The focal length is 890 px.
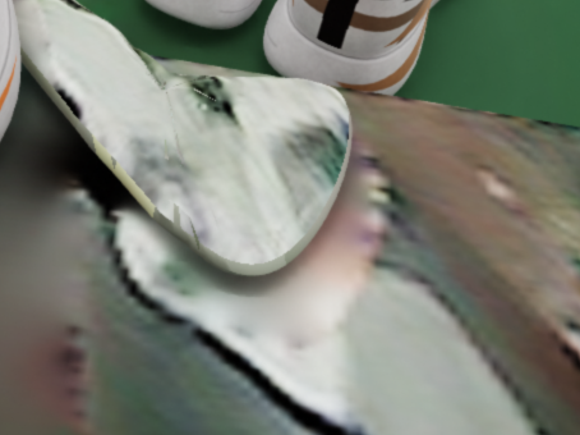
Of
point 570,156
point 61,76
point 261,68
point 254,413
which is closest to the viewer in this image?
point 254,413

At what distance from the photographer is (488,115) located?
47.3cm

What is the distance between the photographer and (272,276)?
1.273 feet

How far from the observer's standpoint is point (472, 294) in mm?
405

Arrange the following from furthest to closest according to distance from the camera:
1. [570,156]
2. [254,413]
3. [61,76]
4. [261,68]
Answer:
[261,68] > [570,156] > [61,76] > [254,413]

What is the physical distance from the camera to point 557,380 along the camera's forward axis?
0.389 metres

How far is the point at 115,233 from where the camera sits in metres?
0.383

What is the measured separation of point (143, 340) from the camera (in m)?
0.357

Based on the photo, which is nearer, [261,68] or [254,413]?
[254,413]

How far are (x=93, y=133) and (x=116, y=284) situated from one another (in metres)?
0.072

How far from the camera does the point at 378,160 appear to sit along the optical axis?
0.440 metres

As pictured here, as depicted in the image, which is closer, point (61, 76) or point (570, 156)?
point (61, 76)

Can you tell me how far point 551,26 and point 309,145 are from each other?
0.860 ft

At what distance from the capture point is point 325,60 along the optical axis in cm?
48.4

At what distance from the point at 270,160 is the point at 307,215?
3.1 centimetres

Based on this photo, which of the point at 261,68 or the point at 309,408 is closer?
the point at 309,408

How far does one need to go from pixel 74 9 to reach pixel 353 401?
23.1 cm

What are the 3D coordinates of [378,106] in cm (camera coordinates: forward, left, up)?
(46.1, -4.5, 5.6)

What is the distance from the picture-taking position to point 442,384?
14.80 inches

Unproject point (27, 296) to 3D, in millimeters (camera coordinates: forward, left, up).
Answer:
(357, 107, -32)

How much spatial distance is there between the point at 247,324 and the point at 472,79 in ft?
0.838

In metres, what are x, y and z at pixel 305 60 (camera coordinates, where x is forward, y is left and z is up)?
(0.488, -0.009, 0.085)

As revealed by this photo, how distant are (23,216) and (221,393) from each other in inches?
4.55
